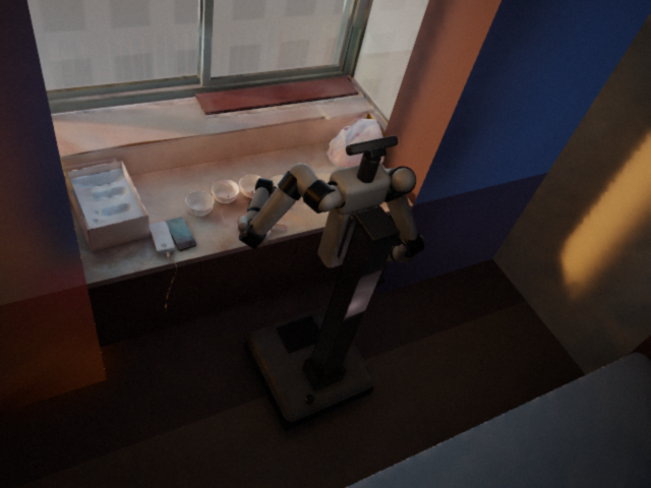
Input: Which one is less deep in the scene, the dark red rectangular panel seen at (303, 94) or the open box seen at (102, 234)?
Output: open box
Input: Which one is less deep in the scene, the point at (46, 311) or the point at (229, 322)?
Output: point at (46, 311)
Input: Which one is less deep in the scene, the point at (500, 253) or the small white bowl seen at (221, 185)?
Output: small white bowl seen at (221, 185)
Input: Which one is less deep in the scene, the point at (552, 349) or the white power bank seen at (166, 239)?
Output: white power bank seen at (166, 239)
